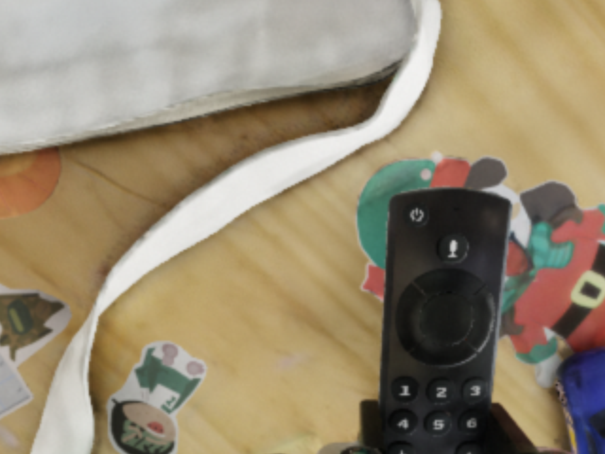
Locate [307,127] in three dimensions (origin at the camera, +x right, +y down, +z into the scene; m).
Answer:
(0.004, -0.035, 0.205)

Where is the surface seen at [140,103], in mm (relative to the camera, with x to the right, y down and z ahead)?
(-59, -41, 201)

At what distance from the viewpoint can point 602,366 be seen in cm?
17.8

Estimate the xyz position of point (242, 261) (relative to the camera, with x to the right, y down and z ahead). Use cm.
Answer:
(-2.4, 2.0, 20.8)

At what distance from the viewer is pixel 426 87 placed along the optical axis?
200 mm

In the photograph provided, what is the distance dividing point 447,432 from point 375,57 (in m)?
0.14

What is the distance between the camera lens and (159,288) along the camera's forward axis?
0.694 feet

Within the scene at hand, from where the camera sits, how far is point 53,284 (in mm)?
216

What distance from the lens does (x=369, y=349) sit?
7.95 inches

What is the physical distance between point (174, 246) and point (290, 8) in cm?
10.2

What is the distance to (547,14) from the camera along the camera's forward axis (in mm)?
195

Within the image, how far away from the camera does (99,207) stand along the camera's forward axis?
0.21 metres

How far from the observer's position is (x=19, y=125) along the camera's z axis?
0.676ft

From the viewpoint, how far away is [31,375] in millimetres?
218
